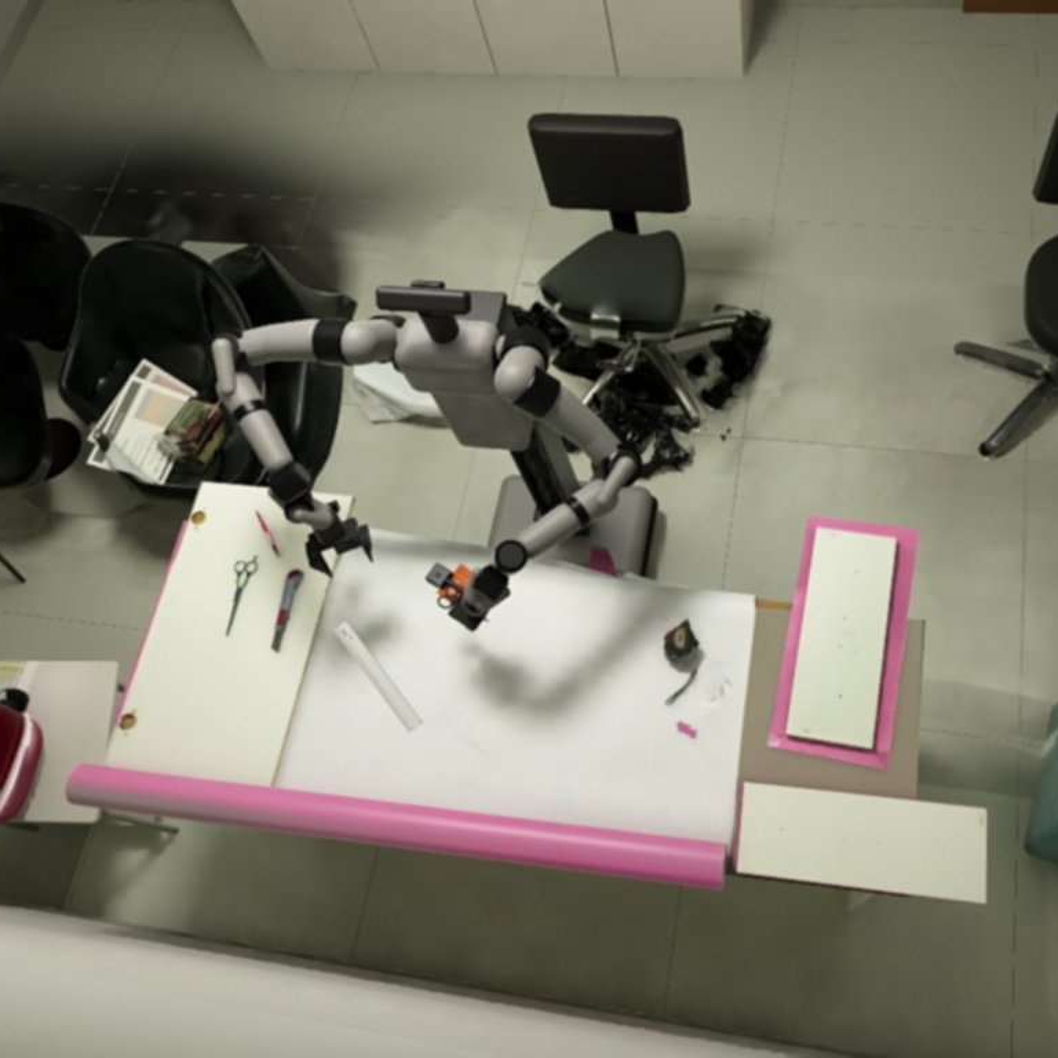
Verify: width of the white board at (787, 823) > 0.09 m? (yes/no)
yes

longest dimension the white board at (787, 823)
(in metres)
0.46 m

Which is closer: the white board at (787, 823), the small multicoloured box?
the white board

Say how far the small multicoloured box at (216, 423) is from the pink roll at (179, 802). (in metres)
1.36 m

